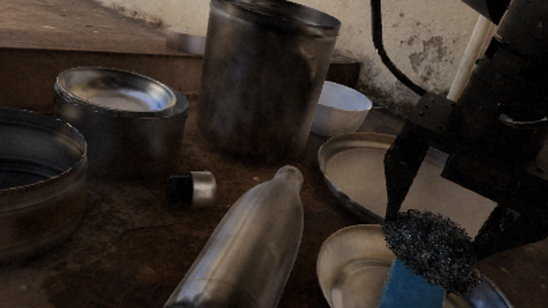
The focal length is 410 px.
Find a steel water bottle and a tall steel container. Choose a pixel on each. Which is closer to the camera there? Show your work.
Steel water bottle: pixel (203, 305), depth: about 22.4 cm
Tall steel container: pixel (261, 107), depth: about 50.5 cm
Comparison: 22.4 < 50.5
Closer to the camera: steel water bottle
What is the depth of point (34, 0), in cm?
168.0
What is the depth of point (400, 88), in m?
0.84
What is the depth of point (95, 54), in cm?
52.8
